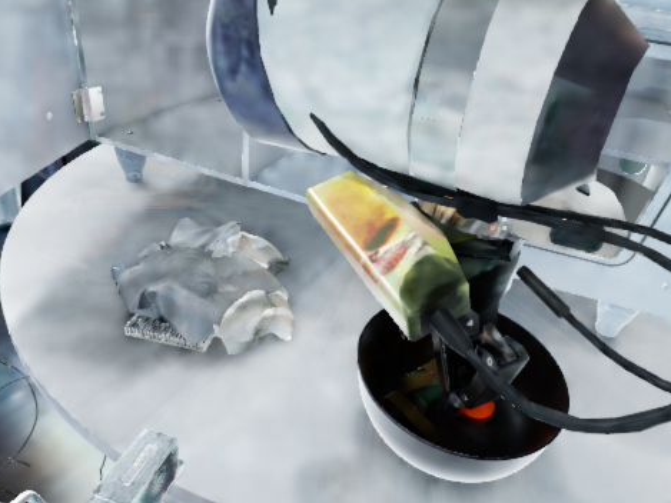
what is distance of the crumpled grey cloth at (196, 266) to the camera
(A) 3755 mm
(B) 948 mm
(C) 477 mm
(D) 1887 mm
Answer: (C)
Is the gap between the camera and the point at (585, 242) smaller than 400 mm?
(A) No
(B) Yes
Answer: (B)
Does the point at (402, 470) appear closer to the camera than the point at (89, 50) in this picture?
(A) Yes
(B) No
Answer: (A)
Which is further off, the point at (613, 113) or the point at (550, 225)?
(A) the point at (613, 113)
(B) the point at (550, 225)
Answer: (B)
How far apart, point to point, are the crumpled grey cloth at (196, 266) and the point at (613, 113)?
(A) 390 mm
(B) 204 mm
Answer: (A)
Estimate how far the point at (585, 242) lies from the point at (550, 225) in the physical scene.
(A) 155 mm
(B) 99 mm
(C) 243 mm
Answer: (B)
